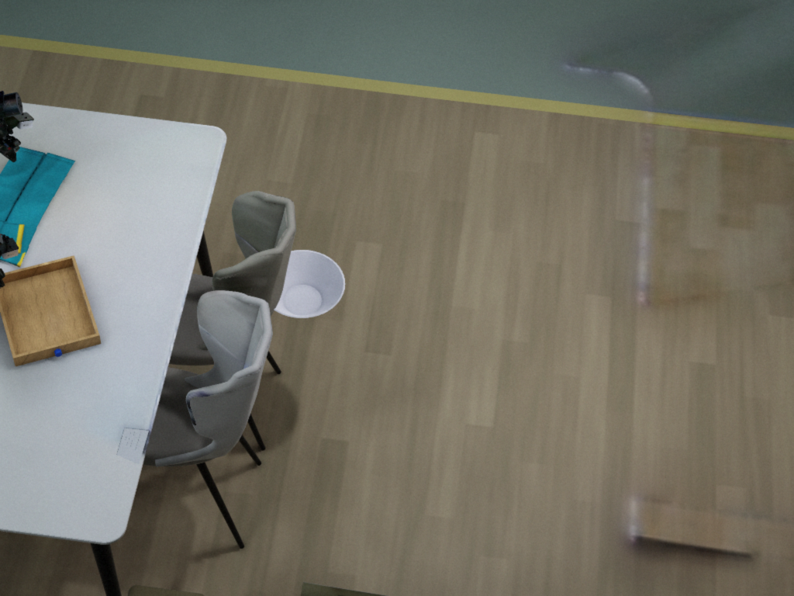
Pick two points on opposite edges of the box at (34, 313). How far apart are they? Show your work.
Real size ~ 23.0 cm
Edges: (3, 322), (88, 299)
Size in the image = sqrt((88 - 3)**2 + (322 - 299)**2) = 88 px
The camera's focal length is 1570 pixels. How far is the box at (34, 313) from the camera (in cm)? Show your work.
Distance from the camera = focal length * real size / size in the image = 1570 * 23.0 / 88 = 410.3 cm
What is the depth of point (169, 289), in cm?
428.6
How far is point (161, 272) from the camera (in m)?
4.32
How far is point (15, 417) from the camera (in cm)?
401.6
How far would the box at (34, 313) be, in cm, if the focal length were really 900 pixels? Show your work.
Distance from the camera = focal length * real size / size in the image = 900 * 23.0 / 88 = 235.2 cm
